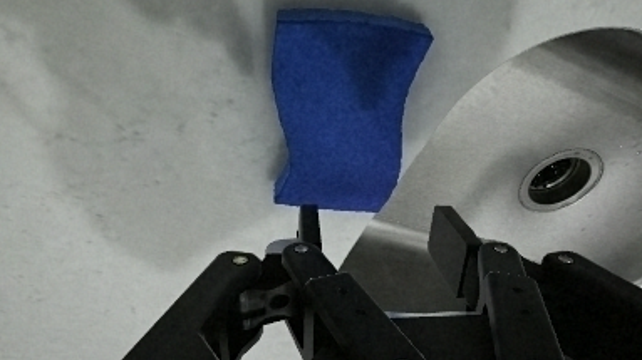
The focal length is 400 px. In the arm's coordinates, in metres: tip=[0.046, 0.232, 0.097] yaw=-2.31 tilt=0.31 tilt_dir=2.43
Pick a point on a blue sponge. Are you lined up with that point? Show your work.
Blue sponge: pixel (354, 166)
Spot straight below the gripper: (354, 139)
Offset right in the image ≈ 0.002 m
Offset up in the image ≈ -0.018 m
Image right, in the arm's axes = (cos(yaw), sin(yaw)) = (cos(-2.31), sin(-2.31)) = (-0.674, -0.739)
Image up, in the arm's axes = (-sin(yaw), cos(yaw)) = (0.739, -0.674)
Move = offset right × image right + offset up × image up = 0.002 × (-0.674, -0.739) + (-0.018) × (0.739, -0.674) = (-0.015, 0.011) m
Goal = tip + move = (0.046, 0.232) + (-0.015, 0.011) = (0.031, 0.243) m
Length of the move = √((-0.015)² + 0.011²) = 0.019 m
Lined up (within 0.02 m)? 0.019 < 0.02, so yes
